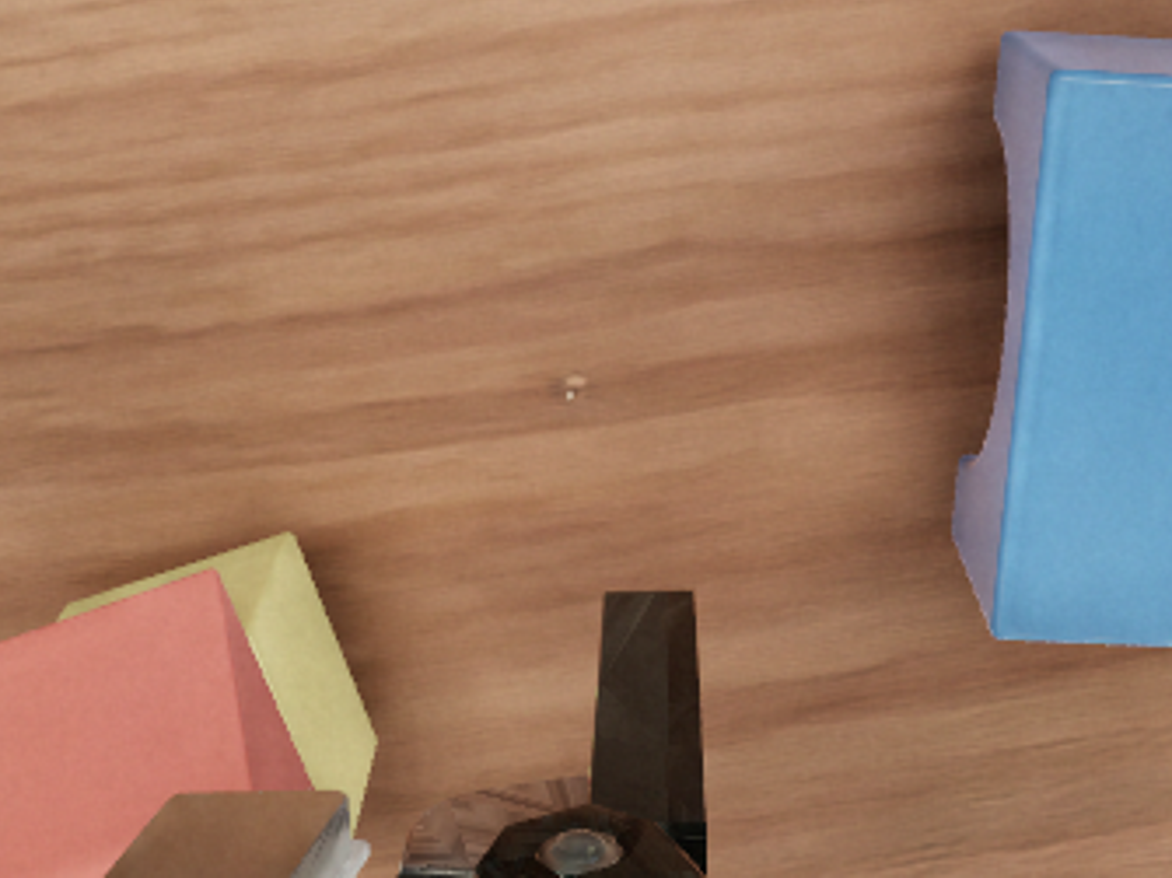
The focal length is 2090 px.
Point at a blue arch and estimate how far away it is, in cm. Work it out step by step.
Pixel: (1072, 543)
Opposite edges: (1110, 643), (1171, 38)
Span in the image = √((1171 − 1110)² + (643 − 38)²) = 608 px
True span ≈ 6.3 cm
Depth = focal length × true span ÷ span in the image = 2090 × 6.3 ÷ 608 = 21.7 cm
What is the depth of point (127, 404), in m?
0.236
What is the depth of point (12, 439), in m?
0.237
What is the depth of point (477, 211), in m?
0.233
